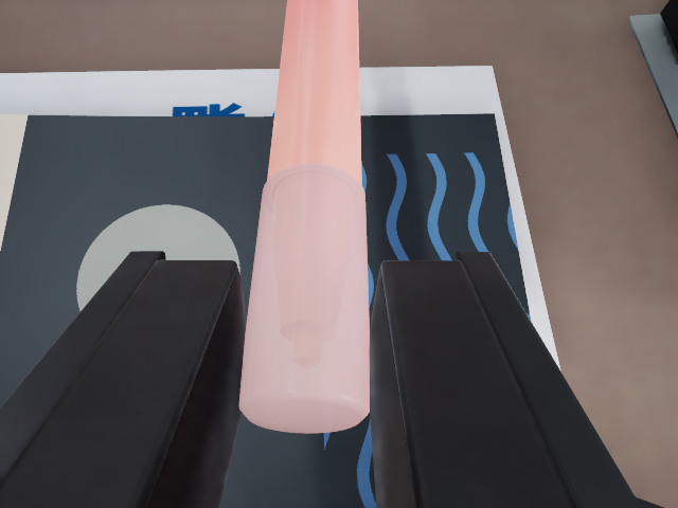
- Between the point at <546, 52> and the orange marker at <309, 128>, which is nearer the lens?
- The orange marker at <309, 128>
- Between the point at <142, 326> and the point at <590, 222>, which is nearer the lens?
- The point at <142, 326>
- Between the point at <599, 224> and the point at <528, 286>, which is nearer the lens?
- The point at <528, 286>
